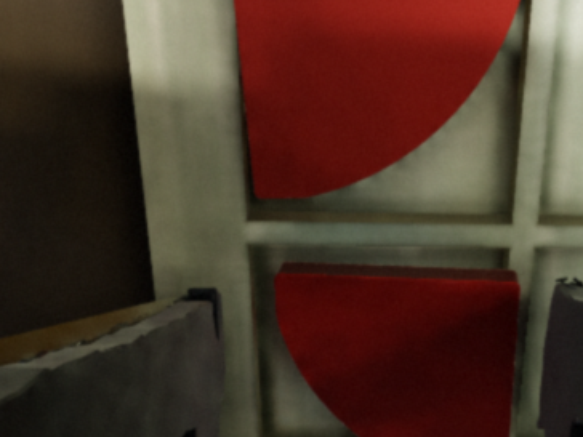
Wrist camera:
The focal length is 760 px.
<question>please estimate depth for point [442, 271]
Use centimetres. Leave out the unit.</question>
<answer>7.6</answer>
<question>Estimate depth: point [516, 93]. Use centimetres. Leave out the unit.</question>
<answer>7.1</answer>
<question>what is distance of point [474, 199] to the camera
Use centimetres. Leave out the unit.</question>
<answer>7.6</answer>
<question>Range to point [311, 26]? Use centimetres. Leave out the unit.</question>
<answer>6.5</answer>
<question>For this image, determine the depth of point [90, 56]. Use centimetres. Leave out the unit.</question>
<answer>7.6</answer>
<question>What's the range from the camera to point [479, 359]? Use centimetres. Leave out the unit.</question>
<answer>7.6</answer>
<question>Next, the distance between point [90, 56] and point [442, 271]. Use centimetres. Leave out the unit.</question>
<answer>4.1</answer>
